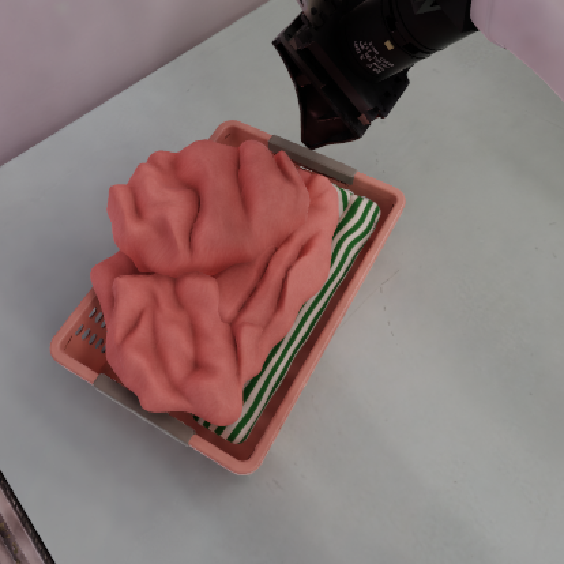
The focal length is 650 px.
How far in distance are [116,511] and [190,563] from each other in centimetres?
7.5

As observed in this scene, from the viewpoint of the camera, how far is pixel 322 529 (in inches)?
21.82

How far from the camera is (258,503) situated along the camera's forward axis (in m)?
0.563

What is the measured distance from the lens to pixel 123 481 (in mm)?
572

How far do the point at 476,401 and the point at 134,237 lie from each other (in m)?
0.332

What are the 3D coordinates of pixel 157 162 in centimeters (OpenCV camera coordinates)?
(-10.2, -9.8, 52.2)

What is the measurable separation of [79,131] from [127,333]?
1.137ft

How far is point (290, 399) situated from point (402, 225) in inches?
10.10

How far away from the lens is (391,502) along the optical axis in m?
0.563

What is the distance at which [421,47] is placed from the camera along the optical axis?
1.411ft

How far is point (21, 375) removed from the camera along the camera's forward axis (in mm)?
615

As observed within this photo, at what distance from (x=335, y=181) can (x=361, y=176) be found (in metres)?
0.030

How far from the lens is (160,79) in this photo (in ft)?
2.560

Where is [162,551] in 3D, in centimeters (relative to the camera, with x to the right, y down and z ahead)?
(-9.8, 21.6, 54.8)

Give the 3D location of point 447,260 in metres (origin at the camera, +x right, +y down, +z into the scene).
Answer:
(0.164, -0.023, 0.661)

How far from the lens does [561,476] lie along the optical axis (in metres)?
0.570

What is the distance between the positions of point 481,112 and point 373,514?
454 millimetres

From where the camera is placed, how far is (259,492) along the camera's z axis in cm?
56.7
